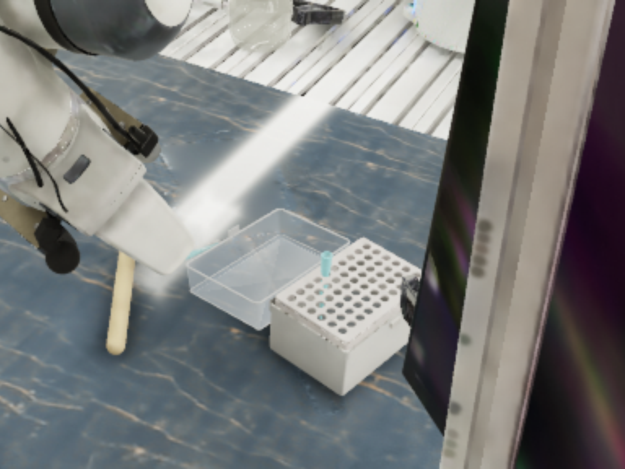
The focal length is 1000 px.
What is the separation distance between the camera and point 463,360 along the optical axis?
0.39m

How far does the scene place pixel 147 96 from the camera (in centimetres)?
114.0

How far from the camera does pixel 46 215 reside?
2.434 feet

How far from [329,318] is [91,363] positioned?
19.5 centimetres

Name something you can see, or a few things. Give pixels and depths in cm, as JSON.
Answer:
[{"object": "black clamp", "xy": [308, 13], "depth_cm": 121.3}, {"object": "white pipette tip box", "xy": [362, 292], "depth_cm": 80.2}, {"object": "wooden stick", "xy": [122, 266], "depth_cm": 87.6}]

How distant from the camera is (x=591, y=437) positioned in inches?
15.81

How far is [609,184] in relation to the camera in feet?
1.20

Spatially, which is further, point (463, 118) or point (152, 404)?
point (152, 404)

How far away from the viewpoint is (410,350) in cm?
54.9

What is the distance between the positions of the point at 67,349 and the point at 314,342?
0.666 ft

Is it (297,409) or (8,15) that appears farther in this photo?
(297,409)

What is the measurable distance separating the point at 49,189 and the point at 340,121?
49.0 cm

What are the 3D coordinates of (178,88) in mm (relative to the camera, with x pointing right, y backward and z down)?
(-155, -1159, -168)

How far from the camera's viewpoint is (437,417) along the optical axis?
1.748 feet

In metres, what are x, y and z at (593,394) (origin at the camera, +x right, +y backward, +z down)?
(0.112, -0.396, 0.064)

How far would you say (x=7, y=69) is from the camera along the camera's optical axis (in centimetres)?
64.1

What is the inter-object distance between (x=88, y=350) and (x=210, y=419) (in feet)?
0.41

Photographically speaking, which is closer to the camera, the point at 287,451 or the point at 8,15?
the point at 8,15
